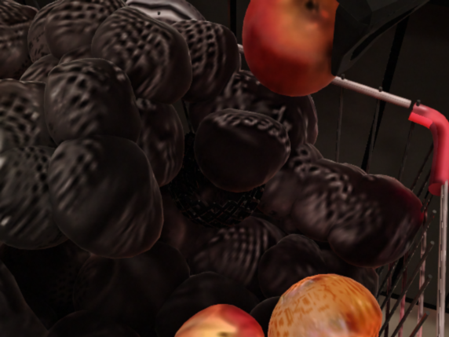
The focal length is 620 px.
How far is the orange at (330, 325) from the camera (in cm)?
47.7
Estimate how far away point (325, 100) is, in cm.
77.8
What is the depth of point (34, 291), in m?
0.58
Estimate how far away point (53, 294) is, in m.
0.59
